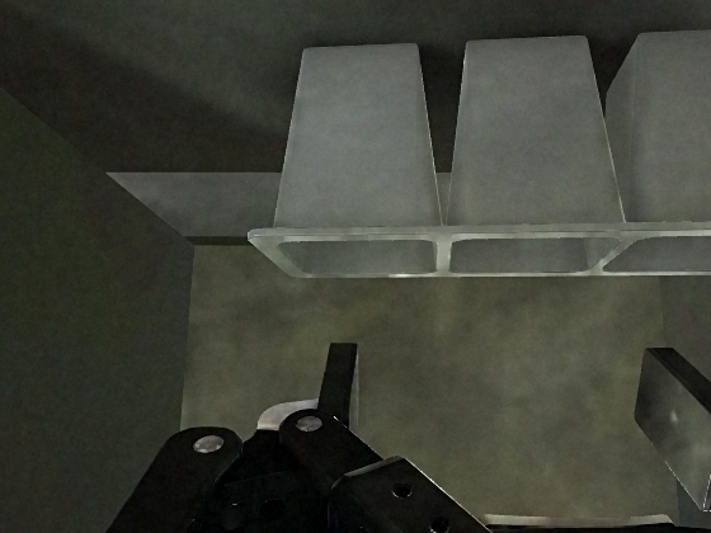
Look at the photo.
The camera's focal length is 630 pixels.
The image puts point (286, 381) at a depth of 36.5 cm.
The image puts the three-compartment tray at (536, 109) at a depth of 15.3 cm.
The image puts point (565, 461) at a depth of 34.7 cm.
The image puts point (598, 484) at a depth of 34.4 cm.
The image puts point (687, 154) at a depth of 14.4 cm.
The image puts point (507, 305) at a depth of 36.8 cm.
